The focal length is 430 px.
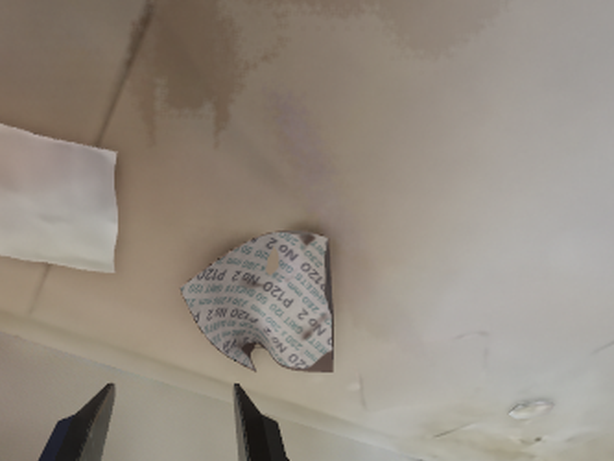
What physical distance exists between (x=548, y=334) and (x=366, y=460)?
195mm

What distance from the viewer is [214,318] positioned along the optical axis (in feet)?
0.881

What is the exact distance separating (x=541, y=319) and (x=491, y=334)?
33mm

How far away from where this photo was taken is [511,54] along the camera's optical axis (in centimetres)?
23.5

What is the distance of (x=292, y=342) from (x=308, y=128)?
0.141 meters

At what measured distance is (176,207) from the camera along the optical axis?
0.781ft

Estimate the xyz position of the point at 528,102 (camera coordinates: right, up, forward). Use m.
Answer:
(0.098, 0.055, 0.251)

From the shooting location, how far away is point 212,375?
1.091 feet

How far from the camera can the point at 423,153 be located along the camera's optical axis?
254 millimetres

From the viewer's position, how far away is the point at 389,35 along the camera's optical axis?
217 mm

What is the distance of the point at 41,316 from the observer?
26.1 cm

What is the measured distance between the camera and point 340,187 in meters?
0.255

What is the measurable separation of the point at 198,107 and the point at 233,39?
0.105 feet

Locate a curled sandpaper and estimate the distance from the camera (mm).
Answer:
[244, 305], 286 mm

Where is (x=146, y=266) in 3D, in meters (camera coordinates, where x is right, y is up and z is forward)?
(-0.103, -0.023, 0.256)
